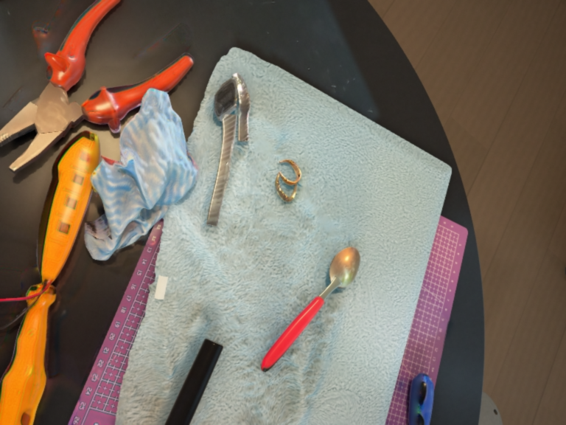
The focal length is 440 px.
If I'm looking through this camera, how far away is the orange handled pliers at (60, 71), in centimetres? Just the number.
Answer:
34
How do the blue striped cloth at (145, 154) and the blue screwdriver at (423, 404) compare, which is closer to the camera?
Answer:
blue striped cloth
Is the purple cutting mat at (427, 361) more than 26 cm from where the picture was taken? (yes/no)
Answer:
yes
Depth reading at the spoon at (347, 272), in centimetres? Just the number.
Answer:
40
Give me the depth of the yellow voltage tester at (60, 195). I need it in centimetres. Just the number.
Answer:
32
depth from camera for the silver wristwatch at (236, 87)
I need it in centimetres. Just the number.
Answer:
39
